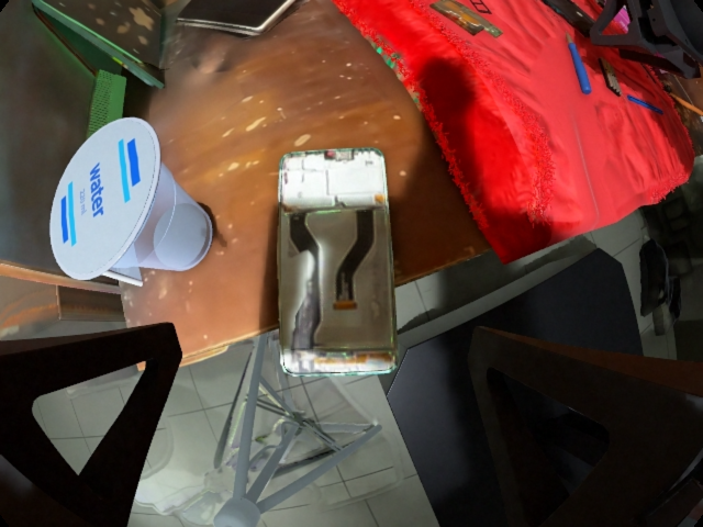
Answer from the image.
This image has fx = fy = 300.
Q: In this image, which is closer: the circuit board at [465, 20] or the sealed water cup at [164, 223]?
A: sealed water cup
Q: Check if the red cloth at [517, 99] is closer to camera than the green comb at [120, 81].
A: Yes
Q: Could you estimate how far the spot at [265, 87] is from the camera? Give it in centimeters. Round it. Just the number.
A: 21
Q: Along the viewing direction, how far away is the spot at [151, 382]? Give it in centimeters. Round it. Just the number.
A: 7
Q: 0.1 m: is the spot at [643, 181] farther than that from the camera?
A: Yes
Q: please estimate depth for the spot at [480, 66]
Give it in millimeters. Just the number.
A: 177
